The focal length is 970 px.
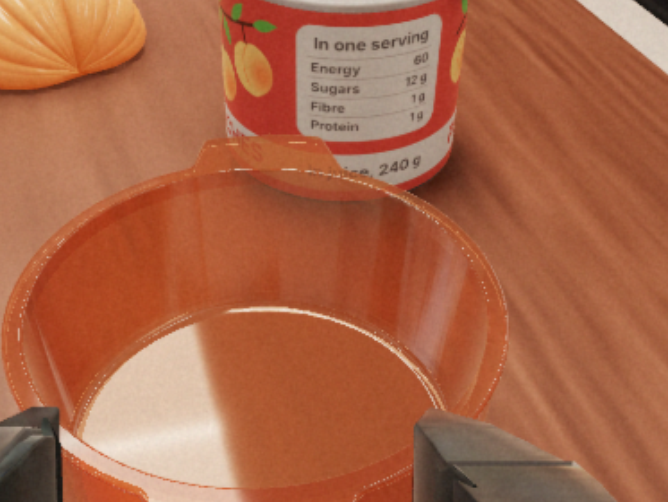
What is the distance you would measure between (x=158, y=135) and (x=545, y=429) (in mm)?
143

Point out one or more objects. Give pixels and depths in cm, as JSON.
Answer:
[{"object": "orange pumpkin", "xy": [65, 4], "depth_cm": 29.4}]

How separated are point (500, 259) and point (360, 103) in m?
0.051

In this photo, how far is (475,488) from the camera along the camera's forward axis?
96 mm

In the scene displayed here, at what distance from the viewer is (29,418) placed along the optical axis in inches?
5.05

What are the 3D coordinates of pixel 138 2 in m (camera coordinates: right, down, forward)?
(-0.070, -0.089, 0.346)

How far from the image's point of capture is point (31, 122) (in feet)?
0.927

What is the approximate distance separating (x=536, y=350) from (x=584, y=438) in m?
0.025

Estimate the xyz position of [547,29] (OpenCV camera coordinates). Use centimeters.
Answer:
(7.2, -7.5, 33.3)

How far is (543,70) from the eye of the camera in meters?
0.311

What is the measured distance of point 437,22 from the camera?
0.230 m

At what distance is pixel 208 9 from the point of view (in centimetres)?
34.2

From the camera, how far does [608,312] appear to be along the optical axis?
22.4cm

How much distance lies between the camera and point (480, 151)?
0.901 feet

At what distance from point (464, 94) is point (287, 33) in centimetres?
8.9
